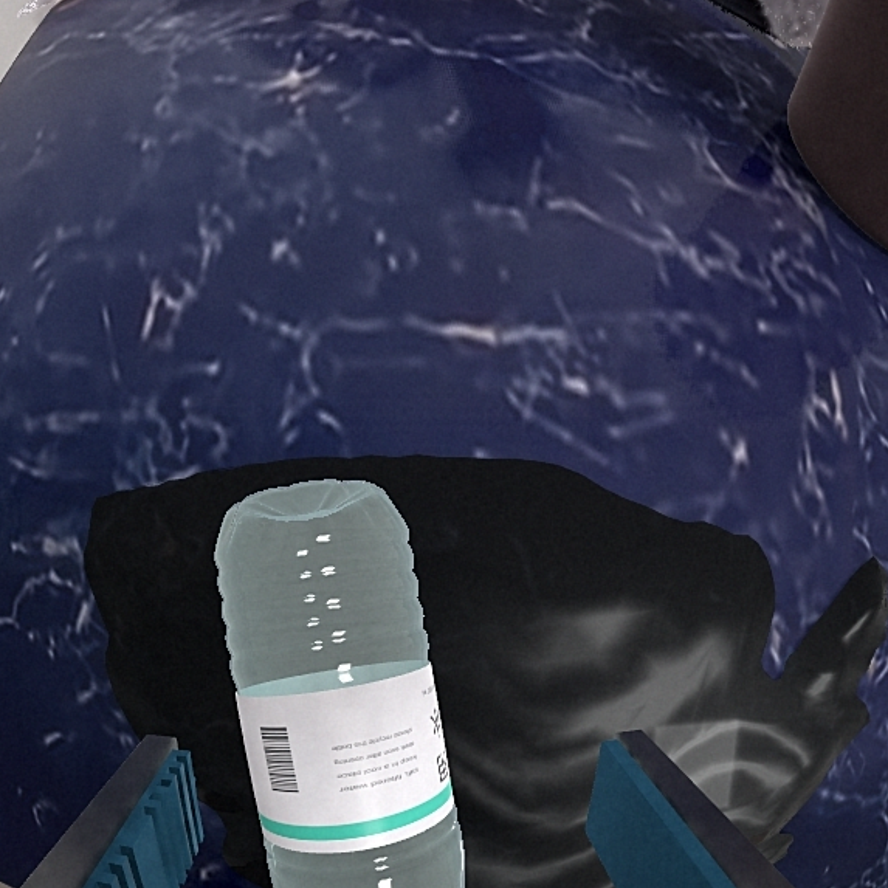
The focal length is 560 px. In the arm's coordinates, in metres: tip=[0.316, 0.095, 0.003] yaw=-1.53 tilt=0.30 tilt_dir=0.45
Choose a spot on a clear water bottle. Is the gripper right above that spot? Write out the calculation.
Clear water bottle: at (375, 873)
Going straight down, the gripper lands at: (415, 729)
Offset right in the picture ≈ -0.010 m
Offset up in the picture ≈ -0.041 m
Picture right, in the arm's axes = (cos(yaw), sin(yaw)) = (cos(-1.53), sin(-1.53)) = (0.041, -0.999)
Picture up, in the arm's axes = (-sin(yaw), cos(yaw)) = (0.999, 0.041)
Move = offset right · picture right + offset up · picture up = -0.010 · (0.041, -0.999) + (-0.041) · (0.999, 0.041) = (-0.041, 0.008) m
Target = tip + move = (0.316, 0.095) + (-0.041, 0.008) = (0.275, 0.103) m
Distance to move = √((-0.041)² + 0.008²) = 0.042 m
Lined up (within 0.02 m)? 0.042 ≥ 0.02, so no
